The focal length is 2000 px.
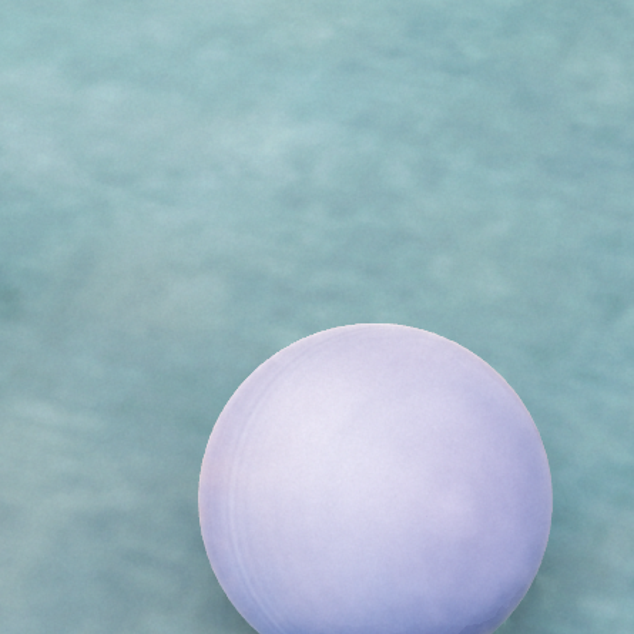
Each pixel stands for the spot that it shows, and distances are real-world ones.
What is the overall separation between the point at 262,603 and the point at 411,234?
0.146m

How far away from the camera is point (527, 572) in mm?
348

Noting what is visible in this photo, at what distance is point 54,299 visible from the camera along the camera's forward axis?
1.503 ft

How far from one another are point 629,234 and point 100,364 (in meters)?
0.125

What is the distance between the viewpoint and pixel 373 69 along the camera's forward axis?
0.517 metres

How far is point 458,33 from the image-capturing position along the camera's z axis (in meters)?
0.527

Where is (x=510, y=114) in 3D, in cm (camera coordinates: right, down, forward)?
(4.8, -5.0, 49.9)

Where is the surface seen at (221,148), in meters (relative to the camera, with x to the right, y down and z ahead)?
(-0.024, -0.041, 0.497)

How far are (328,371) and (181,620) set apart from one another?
7.1 cm

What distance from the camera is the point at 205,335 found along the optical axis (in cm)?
44.6

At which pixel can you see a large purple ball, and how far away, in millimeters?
(418, 480), 331 millimeters

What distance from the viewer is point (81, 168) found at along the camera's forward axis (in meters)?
0.494

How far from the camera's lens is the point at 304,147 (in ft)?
1.623

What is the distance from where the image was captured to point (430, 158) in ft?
1.602
